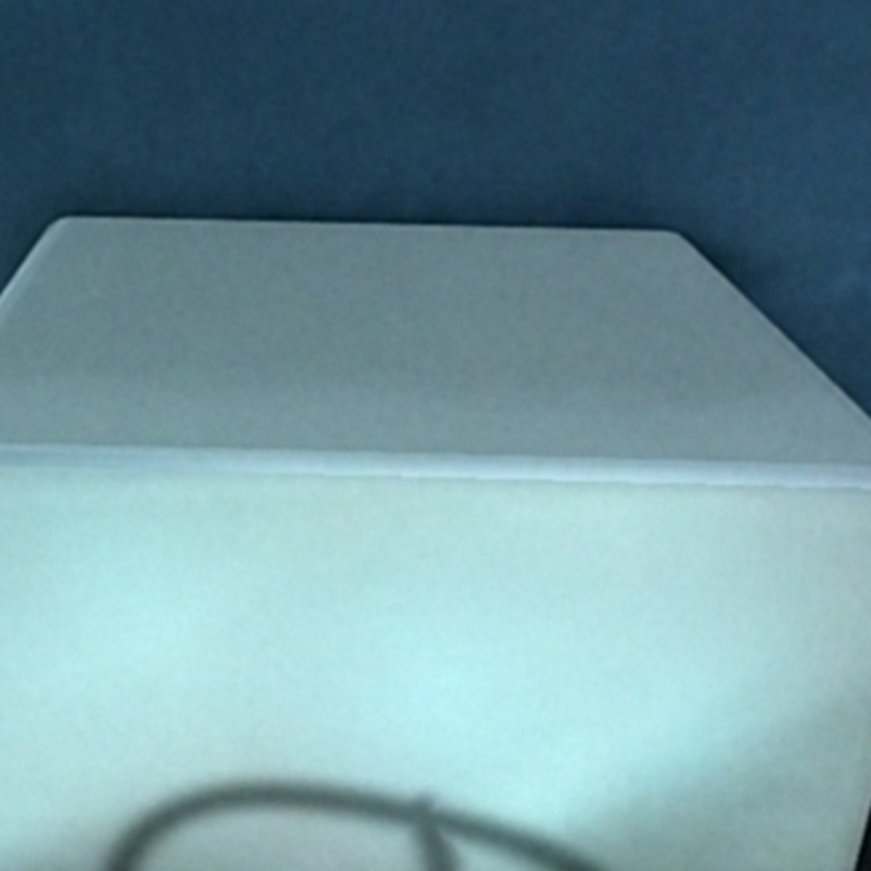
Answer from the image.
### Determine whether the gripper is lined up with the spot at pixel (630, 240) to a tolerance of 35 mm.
No

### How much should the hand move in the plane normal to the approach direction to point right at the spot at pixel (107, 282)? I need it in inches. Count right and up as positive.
[-0.9, 1.6]

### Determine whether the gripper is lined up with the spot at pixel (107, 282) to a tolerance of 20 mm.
No

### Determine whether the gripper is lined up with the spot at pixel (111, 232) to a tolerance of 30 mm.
No

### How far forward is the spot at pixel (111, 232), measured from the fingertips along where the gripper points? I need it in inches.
1.2

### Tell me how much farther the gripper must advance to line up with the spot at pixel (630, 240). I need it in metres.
0.033

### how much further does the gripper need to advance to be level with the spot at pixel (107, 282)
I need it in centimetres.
1.2

